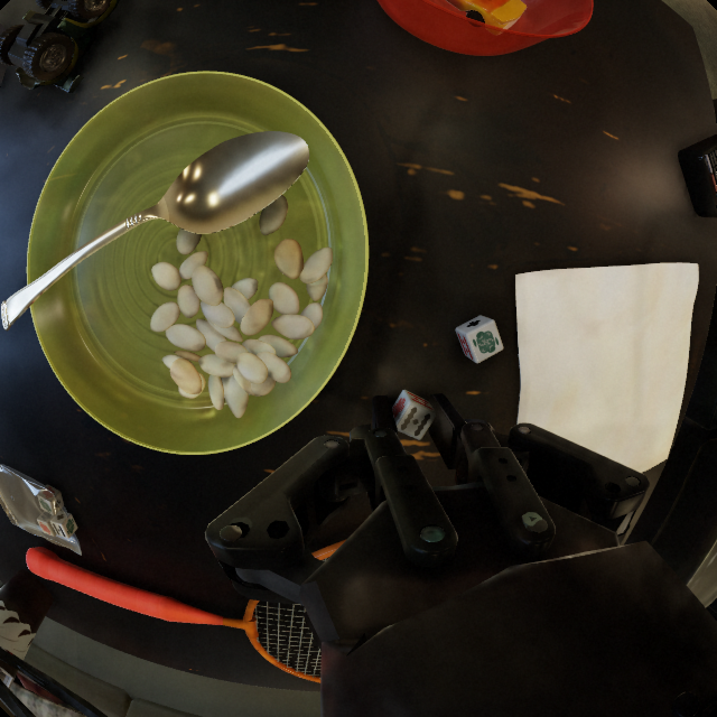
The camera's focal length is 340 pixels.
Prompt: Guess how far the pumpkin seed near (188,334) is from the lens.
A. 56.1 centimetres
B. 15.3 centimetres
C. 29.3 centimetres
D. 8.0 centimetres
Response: B

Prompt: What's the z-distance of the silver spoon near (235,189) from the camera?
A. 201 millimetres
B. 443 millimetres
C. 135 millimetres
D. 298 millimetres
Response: C

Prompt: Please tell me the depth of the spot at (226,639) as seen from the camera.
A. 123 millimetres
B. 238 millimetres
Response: B

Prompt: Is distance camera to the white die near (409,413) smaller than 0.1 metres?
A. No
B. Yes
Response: A

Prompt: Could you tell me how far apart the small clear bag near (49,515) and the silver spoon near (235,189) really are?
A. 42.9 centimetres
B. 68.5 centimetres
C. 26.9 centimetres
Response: C

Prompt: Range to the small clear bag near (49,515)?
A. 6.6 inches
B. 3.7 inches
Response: A

